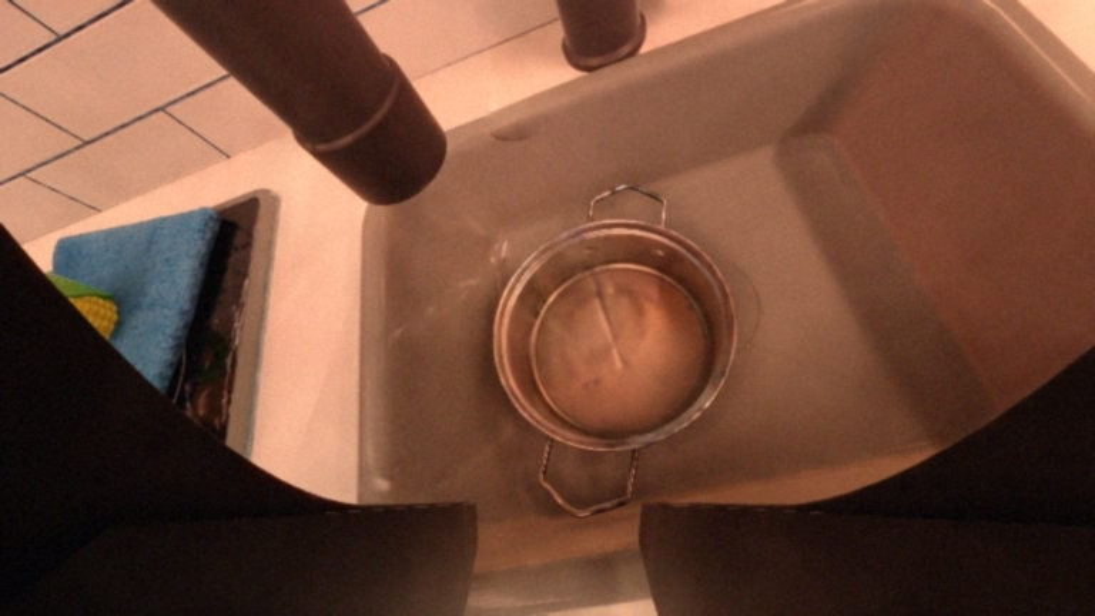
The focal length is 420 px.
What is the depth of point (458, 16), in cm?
19.4
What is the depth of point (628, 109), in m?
0.181
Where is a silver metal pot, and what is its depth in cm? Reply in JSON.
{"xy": [616, 377], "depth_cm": 19.6}
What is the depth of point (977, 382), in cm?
15.7
